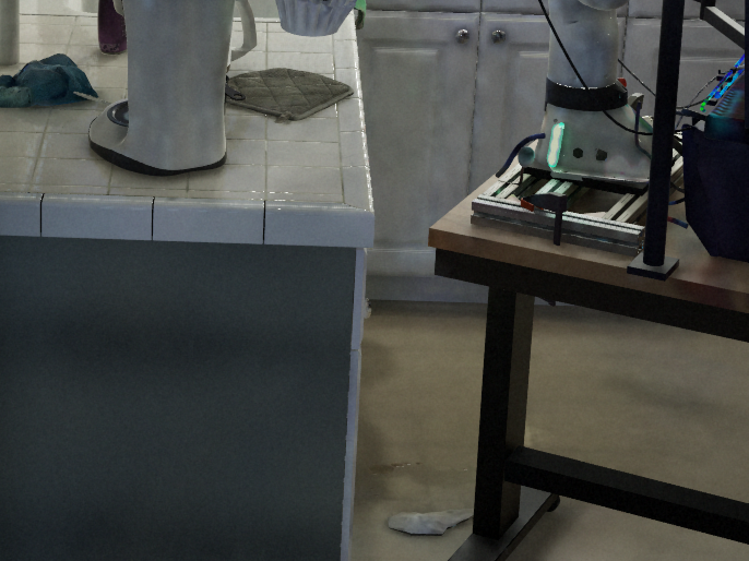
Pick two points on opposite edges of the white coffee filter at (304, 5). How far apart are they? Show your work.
Physical size ≈ 10.9 cm
Edge pixels: (276, 2), (351, 10)
Size in the image = sqrt((351 - 276)^2 + (10 - 2)^2) = 75 px
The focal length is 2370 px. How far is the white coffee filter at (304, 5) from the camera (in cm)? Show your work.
Distance = focal length * physical size / size in the image = 2370 * 10.9 / 75 = 344.4 cm
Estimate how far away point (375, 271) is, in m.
5.20
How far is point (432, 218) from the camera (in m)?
5.16
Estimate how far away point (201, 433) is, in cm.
343.3
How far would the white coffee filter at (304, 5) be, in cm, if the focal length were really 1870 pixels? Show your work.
Distance = focal length * physical size / size in the image = 1870 * 10.9 / 75 = 271.8 cm
